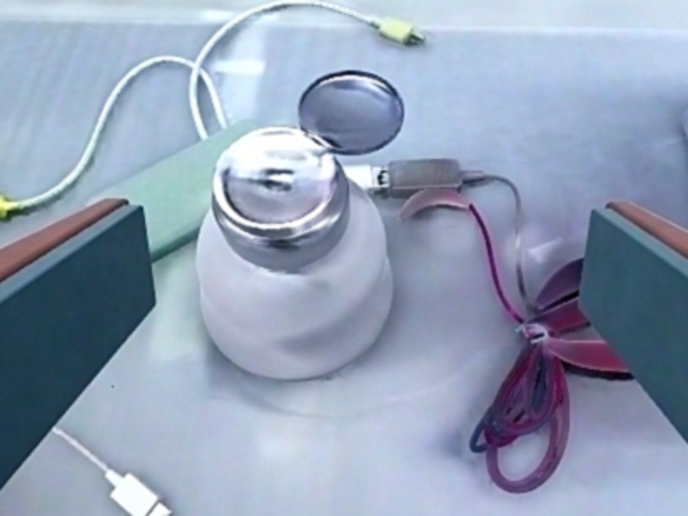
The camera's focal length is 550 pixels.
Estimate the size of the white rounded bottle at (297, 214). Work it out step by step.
True size ≈ 12.0 cm
Edge pixels: (287, 382), (306, 88)
Size in the image = √((306 − 287)² + (382 − 88)²) = 295 px
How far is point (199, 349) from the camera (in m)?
0.25
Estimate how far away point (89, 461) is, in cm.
23.0
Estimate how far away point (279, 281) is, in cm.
19.5
